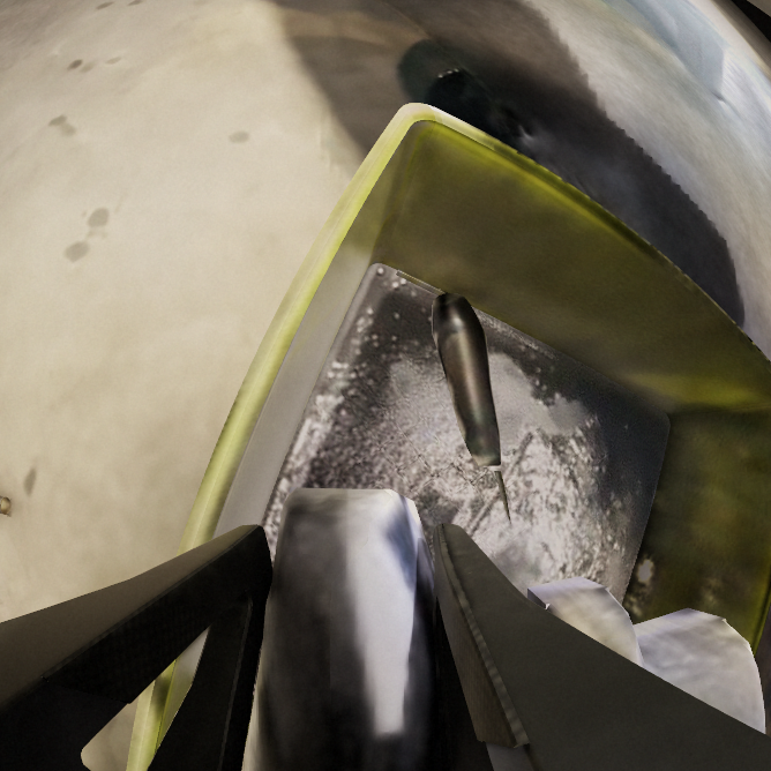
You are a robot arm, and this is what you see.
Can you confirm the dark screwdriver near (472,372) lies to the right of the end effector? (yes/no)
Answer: yes
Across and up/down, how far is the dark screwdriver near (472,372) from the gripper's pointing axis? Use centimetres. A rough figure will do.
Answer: Shift 6 cm right and 3 cm down.
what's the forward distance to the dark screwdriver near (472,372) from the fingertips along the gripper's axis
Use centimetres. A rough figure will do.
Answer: 22 cm along the approach axis.
